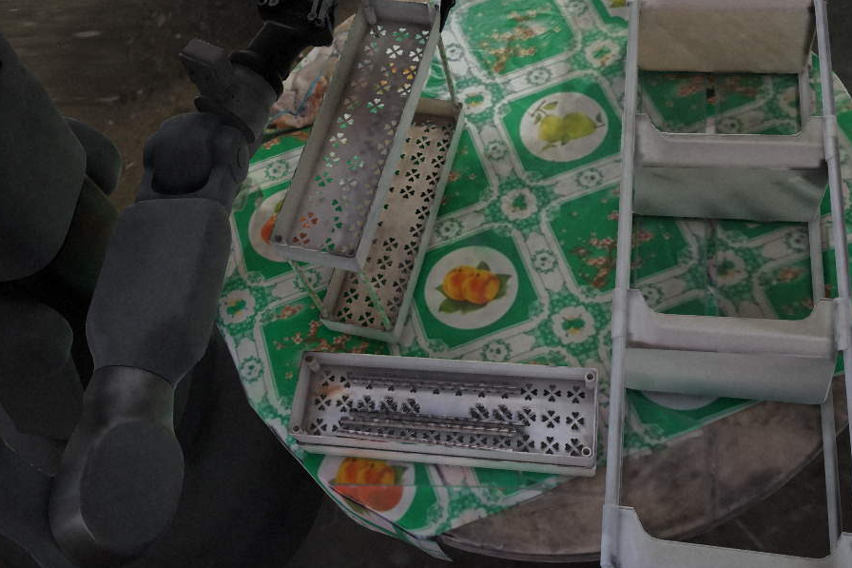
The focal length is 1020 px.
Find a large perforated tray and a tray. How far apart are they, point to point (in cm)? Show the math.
Large perforated tray: at (338, 88), depth ~ 118.8 cm
Tray: at (304, 383), depth ~ 117.8 cm
Gap across the image ~ 34.4 cm
Depth gap = 118.8 - 117.8 = 1.0 cm
Distance = sqrt(gap across the image**2 + depth gap**2) = sqrt(34.4**2 + 1.0**2) = 34.4 cm
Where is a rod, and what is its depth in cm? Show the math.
Pixel: (457, 385)
Opposite edges: (349, 378), (521, 389)
Size in the image = sqrt((521 - 349)**2 + (389 - 378)**2) = 172 px
Real size ~ 19.9 cm
Distance from the camera = focal length * real size / size in the image = 1020 * 19.9 / 172 = 118.0 cm
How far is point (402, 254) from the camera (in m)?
1.301
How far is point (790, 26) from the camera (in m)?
1.256
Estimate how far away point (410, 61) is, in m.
1.206
